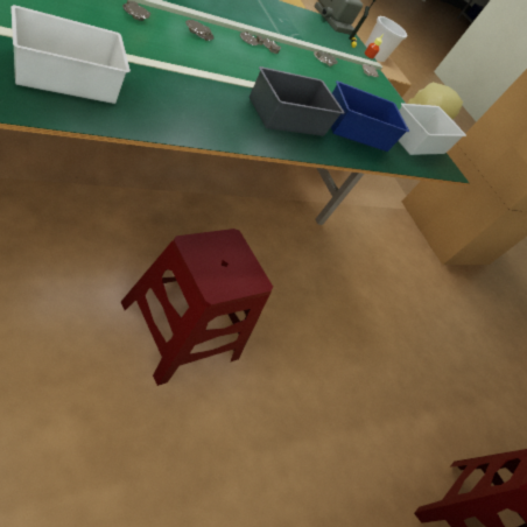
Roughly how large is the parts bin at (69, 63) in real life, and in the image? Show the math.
Physical size ≈ 34.5 cm
Edge pixels: (14, 44), (129, 67)
Size in pixels = √((129 - 14)² + (67 - 44)²) = 117 px
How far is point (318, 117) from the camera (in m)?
1.730
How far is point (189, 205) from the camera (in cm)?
242.2
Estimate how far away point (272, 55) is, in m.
2.116
